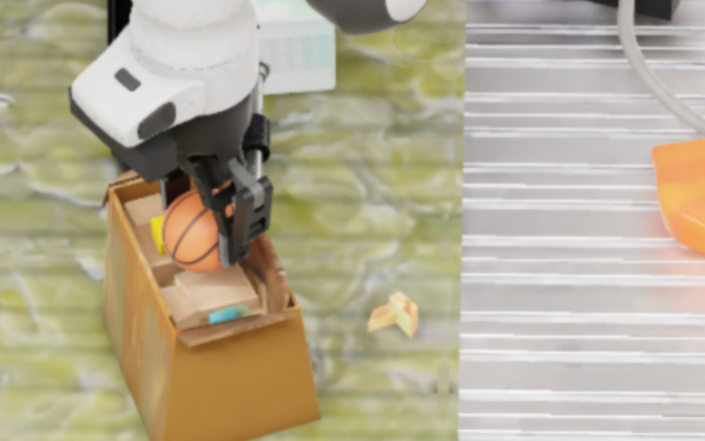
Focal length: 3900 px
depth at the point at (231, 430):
2.90 m
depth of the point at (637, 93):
3.17 m
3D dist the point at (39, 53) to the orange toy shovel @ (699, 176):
0.56 m
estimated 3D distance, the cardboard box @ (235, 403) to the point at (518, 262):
0.29 m
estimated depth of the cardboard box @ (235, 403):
2.88 m
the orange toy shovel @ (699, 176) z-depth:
3.04 m
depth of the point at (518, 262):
3.04 m
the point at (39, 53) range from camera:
3.21 m
